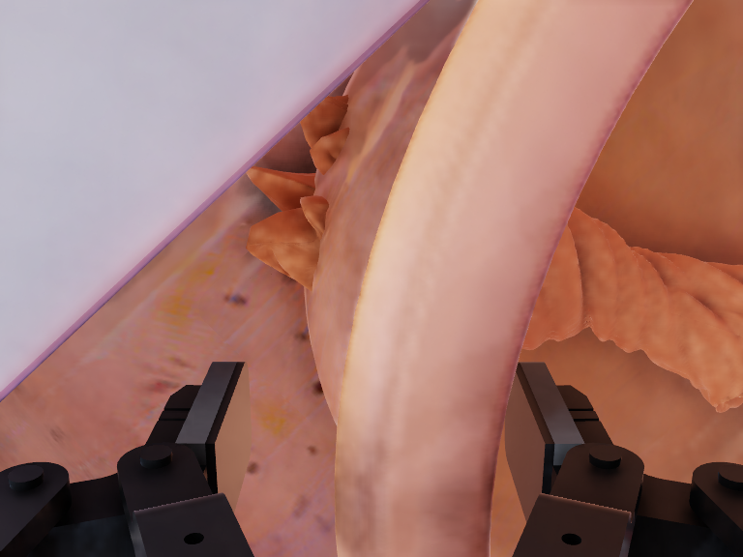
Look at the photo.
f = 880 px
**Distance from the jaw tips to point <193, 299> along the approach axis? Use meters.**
0.100

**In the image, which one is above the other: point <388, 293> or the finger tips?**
Point <388, 293>

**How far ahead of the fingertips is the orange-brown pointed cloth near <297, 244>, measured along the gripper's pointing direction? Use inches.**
3.0

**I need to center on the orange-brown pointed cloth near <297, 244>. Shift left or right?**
left

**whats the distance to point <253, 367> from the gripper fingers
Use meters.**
0.120

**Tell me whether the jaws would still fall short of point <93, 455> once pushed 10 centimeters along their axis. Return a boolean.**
False

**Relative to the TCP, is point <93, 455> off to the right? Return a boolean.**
False

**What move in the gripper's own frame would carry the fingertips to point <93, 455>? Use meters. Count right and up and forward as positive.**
-0.084, -0.049, 0.068

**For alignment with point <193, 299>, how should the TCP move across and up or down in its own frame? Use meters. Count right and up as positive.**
-0.058, -0.011

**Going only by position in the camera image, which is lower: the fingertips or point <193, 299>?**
The fingertips

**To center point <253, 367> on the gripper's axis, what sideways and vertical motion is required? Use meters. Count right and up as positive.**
-0.041, -0.038

